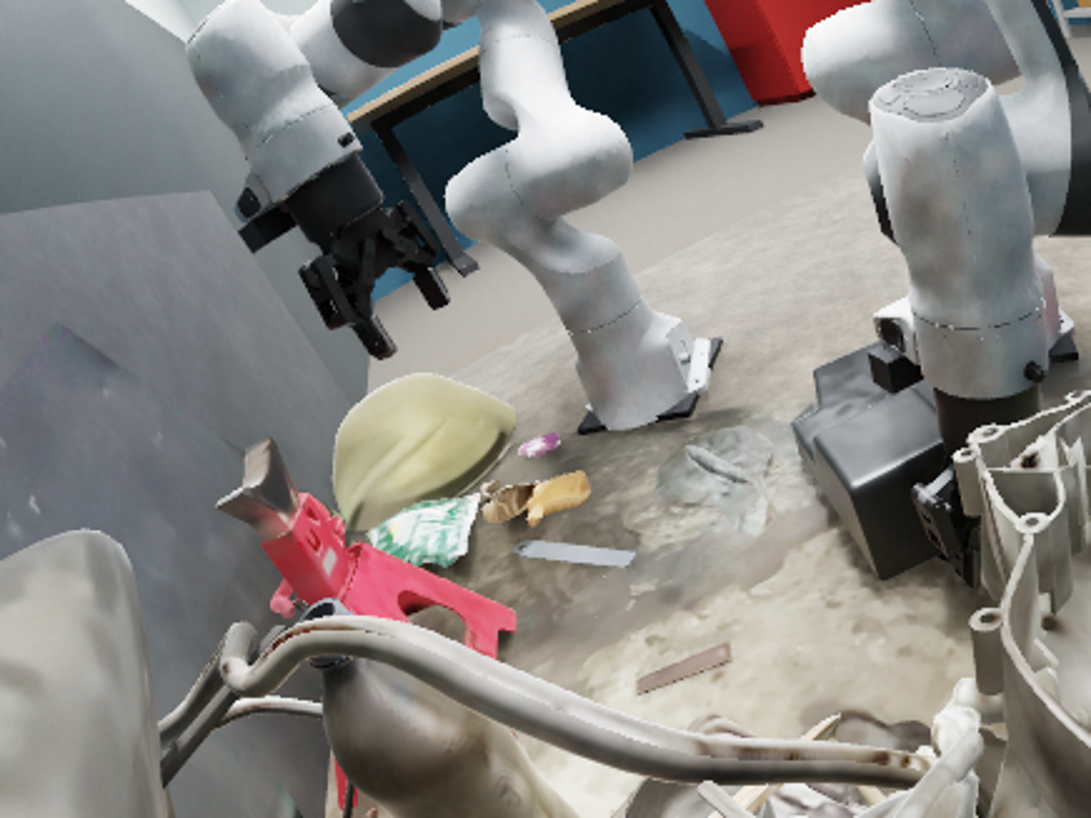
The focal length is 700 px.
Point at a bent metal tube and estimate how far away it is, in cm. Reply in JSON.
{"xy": [566, 709], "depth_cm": 18.9}
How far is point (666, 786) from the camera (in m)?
0.346
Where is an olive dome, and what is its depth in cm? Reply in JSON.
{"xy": [384, 446], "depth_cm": 101.0}
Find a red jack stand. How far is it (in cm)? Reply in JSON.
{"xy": [289, 514], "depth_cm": 53.2}
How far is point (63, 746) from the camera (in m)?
0.155
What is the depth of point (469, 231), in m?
0.827
